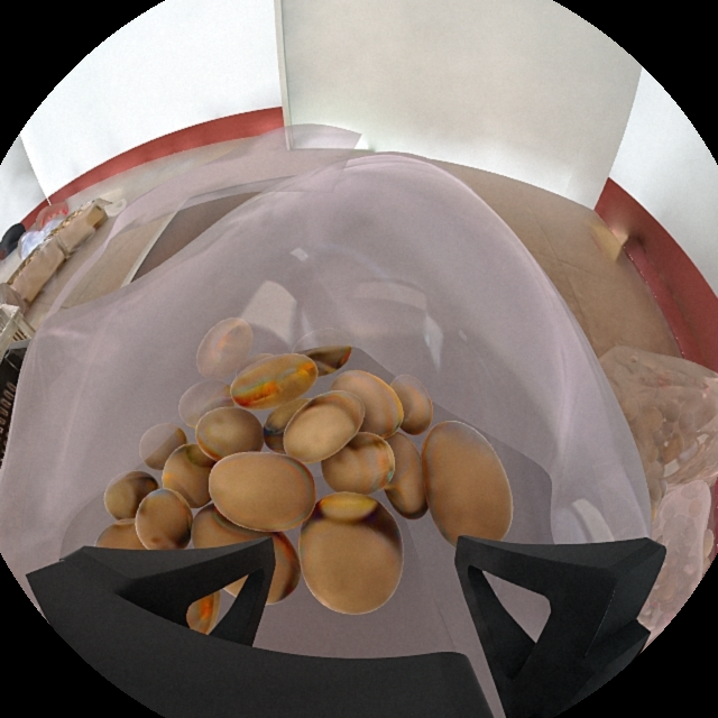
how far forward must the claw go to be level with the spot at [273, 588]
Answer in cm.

2.6 cm

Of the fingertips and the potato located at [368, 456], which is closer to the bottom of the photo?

the fingertips

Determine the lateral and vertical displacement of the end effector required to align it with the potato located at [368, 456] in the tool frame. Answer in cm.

0.3 cm to the right, 2.8 cm up

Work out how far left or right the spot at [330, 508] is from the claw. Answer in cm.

1.8 cm to the left

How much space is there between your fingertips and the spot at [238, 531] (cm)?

8.1 cm

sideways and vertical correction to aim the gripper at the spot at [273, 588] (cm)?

4.9 cm to the left, 4.7 cm down

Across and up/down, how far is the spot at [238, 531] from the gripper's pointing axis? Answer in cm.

7.0 cm to the left, 1.6 cm down

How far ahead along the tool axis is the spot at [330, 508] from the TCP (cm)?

4.7 cm

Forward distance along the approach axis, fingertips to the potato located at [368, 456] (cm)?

5.7 cm

